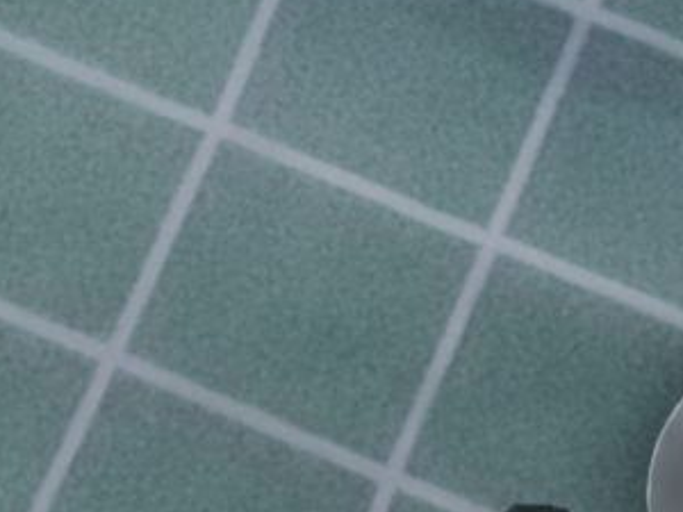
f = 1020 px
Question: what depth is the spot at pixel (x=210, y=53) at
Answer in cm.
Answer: Approximately 16.7 cm.

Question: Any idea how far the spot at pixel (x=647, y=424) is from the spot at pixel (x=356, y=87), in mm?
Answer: They're about 70 mm apart.

